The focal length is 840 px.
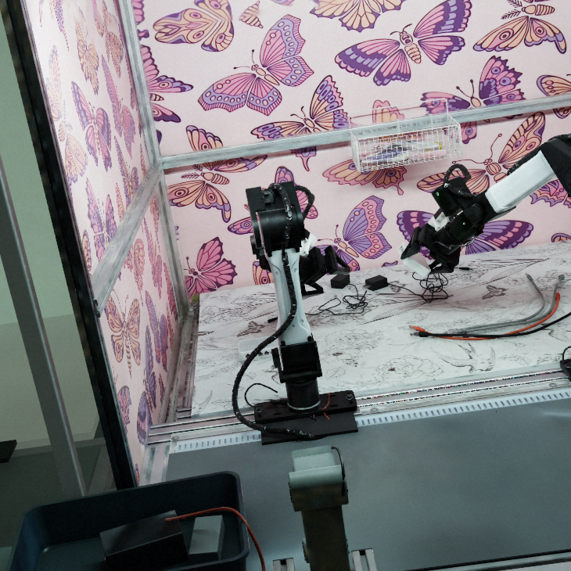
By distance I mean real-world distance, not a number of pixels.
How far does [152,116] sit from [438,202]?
0.822 meters

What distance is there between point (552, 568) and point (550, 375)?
0.564m

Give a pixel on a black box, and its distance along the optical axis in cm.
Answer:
(153, 551), 124.6 cm

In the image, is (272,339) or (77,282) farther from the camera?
(272,339)

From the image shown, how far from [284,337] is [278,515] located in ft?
1.172

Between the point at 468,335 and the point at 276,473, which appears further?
the point at 468,335

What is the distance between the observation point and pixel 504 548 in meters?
1.213

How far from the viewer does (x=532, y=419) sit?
1523mm

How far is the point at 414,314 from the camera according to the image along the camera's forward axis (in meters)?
2.041

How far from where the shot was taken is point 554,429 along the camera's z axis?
1.486m

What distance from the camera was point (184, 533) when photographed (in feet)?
4.374

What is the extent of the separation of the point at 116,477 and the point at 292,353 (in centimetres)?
41.8

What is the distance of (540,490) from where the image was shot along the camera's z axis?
52.27 inches

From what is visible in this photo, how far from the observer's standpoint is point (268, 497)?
1403mm

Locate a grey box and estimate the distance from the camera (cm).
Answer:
(207, 543), 126.0 cm

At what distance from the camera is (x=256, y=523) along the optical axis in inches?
52.73

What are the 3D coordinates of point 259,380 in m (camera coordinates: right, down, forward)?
(-0.057, 0.207, 1.824)

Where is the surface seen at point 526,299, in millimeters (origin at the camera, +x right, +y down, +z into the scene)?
(576, 35, 2037)

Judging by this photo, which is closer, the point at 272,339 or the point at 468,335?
the point at 272,339
